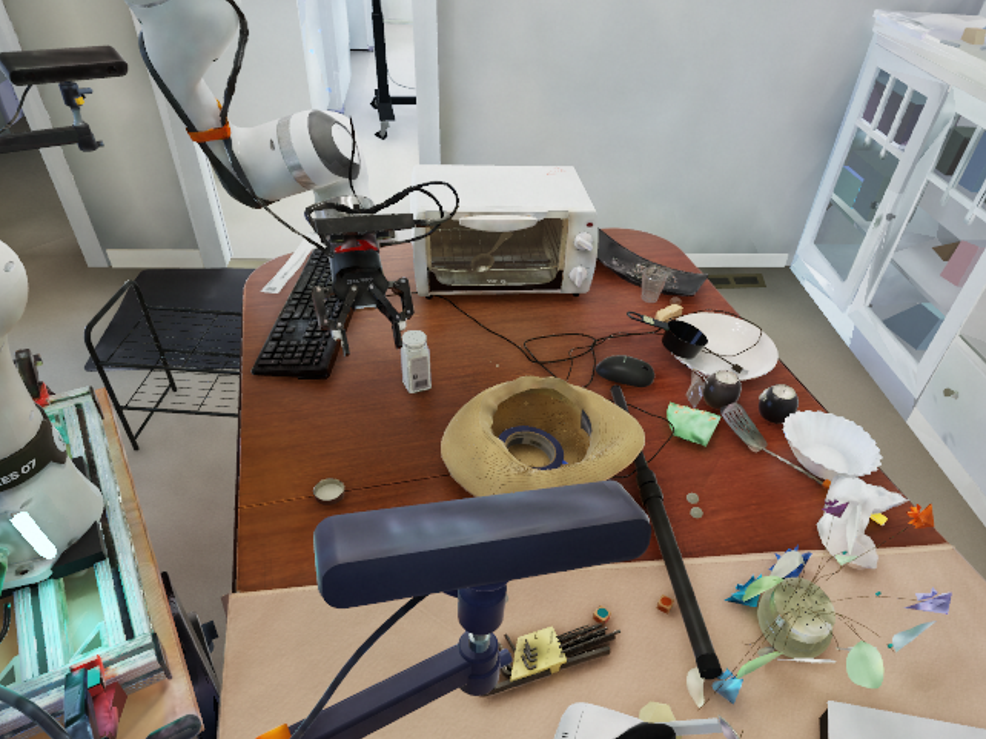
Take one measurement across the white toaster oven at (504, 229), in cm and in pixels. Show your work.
Actual size ≈ 27.8 cm
Edge pixels: (503, 166), (505, 293)
Size in the image = √((505 − 503)² + (293 − 166)²) = 127 px
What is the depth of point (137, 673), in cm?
68.4
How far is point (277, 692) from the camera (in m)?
0.781
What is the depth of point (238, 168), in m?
0.877
